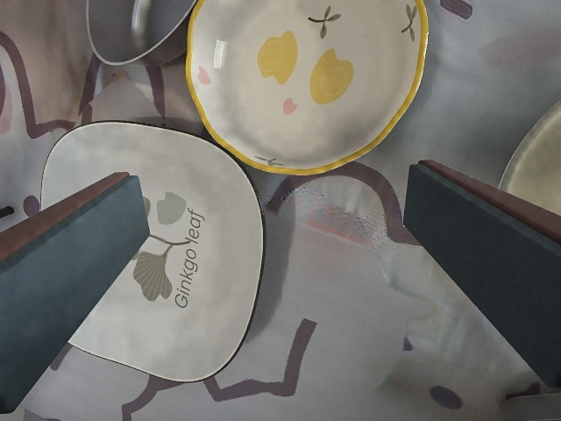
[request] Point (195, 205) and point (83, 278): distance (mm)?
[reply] 196 millimetres
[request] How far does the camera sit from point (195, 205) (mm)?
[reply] 259 millimetres
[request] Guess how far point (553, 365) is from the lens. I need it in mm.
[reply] 47 millimetres
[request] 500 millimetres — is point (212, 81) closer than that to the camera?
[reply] Yes
